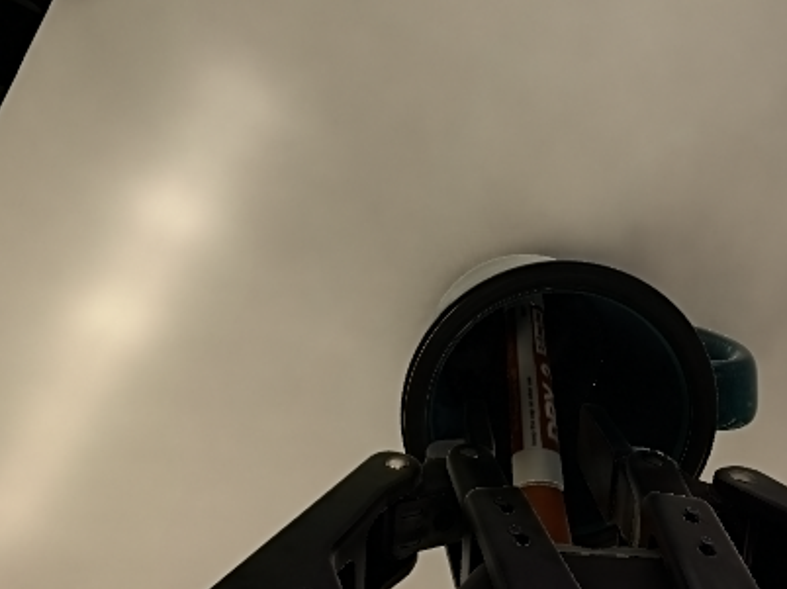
whats the distance gripper tips -> the spot at pixel (47, 28)
Use centimetres. Reply in plain English.
The distance from the fingertips to the spot at pixel (47, 28) is 28.2 centimetres.
To center the spot at pixel (114, 331) on the gripper's axis, what sideways and vertical motion is required? Use centimetres. Reply in plain English.
Aiming the tool tip at the spot at pixel (114, 331) without moving forward requires 20.2 centimetres to the left and 1.6 centimetres up.
Give the straight-line distance between the marker located at (527, 312) and the tool tip. Use centimetres. Reply in plain English.
The distance separating the marker located at (527, 312) from the fingertips is 5.0 centimetres.
How should the TCP move, along its own three axes, to reach the spot at pixel (568, 73)? Use centimetres. Reply in plain English.
Relative to the jaws and in their own frame, the spot at pixel (568, 73) is 2.8 centimetres to the right, 14.2 centimetres up and 7.8 centimetres forward.
